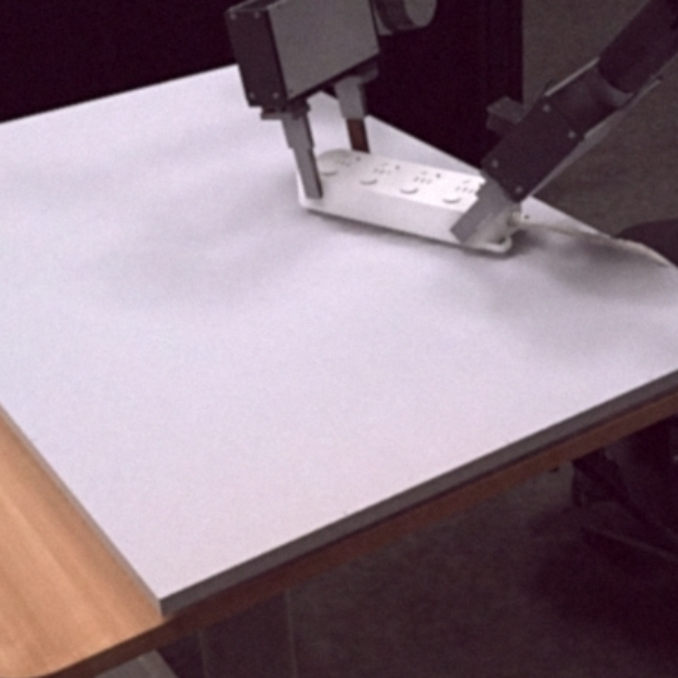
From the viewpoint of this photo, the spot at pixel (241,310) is 110.3cm away.
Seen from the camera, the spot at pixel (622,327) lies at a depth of 103.4cm.
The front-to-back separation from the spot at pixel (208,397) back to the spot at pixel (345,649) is 71.3cm.
